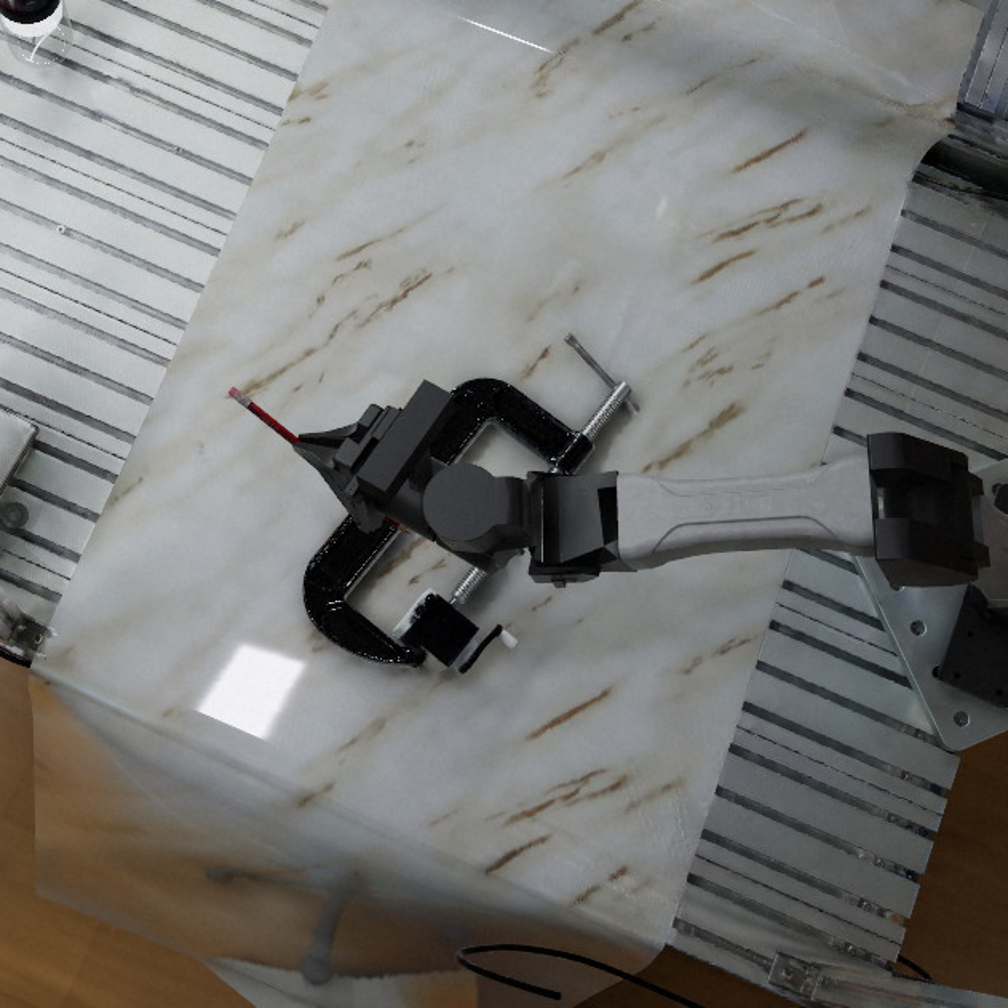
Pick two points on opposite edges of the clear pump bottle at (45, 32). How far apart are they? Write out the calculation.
Real size ≈ 6.3 cm
Endpoints: (7, 43), (71, 25)
Size in the image = sqrt((71 - 7)^2 + (43 - 25)^2) = 66 px
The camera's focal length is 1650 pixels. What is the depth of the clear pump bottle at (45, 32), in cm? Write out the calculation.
Distance from the camera = focal length * real size / size in the image = 1650 * 6.3 / 66 = 157.5 cm
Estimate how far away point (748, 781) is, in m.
1.476
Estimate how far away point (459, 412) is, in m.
1.538
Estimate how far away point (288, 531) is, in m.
1.512
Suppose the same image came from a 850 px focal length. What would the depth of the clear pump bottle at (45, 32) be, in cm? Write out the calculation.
Distance from the camera = focal length * real size / size in the image = 850 * 6.3 / 66 = 81.1 cm
